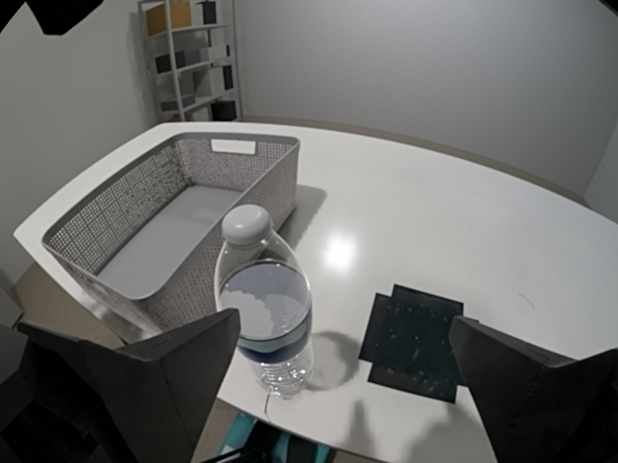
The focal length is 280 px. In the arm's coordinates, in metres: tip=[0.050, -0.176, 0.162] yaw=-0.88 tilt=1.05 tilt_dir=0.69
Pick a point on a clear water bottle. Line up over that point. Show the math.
Clear water bottle: pixel (282, 371)
Spot straight below the gripper: (331, 423)
Gap right in the image ≈ -0.043 m
Gap up in the image ≈ 0.025 m
Image right, in the arm's axes = (cos(yaw), sin(yaw)) = (cos(-0.88), sin(-0.88)) = (0.637, -0.771)
Image up, in the arm's axes = (-sin(yaw), cos(yaw)) = (0.771, 0.637)
Move = gap right × image right + gap up × image up = -0.043 × (0.637, -0.771) + 0.025 × (0.771, 0.637) = (-0.008, 0.049) m
New position = tip + move = (0.050, -0.176) + (-0.008, 0.049) = (0.042, -0.127) m
Length of the move = √((-0.008)² + 0.049²) = 0.050 m
Lined up before moving (within 0.02 m)? 0.050 ≥ 0.02, so no
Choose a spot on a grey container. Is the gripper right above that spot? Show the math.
Grey container: pixel (159, 279)
Spot straight below the gripper: (331, 423)
Gap right in the image ≈ -0.258 m
Gap up in the image ≈ 0.173 m
Image right, in the arm's axes = (cos(yaw), sin(yaw)) = (cos(-0.88), sin(-0.88)) = (0.637, -0.771)
Image up, in the arm's axes = (-sin(yaw), cos(yaw)) = (0.771, 0.637)
Move = gap right × image right + gap up × image up = -0.258 × (0.637, -0.771) + 0.173 × (0.771, 0.637) = (-0.031, 0.309) m
New position = tip + move = (0.050, -0.176) + (-0.031, 0.309) = (0.019, 0.133) m
Length of the move = √((-0.031)² + 0.309²) = 0.311 m
Lined up (within 0.02 m)? 0.311 ≥ 0.02, so no
